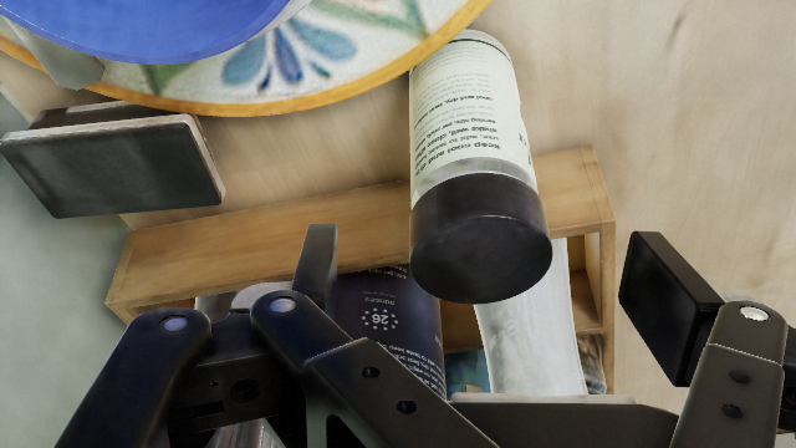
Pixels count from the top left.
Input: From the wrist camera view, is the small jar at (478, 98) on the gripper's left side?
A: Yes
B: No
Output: B
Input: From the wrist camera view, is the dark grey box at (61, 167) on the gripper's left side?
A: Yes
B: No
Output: A
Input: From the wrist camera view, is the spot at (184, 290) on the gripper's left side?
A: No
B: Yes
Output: B
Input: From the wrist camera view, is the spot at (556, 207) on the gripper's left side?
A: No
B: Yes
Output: A
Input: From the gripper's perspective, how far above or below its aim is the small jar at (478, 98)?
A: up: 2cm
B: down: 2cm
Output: A
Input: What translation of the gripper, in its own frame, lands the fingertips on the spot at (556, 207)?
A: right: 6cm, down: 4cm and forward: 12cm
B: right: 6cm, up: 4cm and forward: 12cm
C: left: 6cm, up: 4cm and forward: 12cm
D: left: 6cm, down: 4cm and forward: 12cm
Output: A
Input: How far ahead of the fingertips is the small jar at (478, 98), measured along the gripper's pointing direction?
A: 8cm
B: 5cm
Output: A
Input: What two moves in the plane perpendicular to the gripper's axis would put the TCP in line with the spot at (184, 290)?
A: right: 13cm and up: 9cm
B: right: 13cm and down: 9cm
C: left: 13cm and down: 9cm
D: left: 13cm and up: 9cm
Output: C
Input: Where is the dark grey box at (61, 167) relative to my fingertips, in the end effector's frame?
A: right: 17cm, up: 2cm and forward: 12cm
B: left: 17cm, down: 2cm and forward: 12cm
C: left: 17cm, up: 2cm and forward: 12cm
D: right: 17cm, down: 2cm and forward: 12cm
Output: B
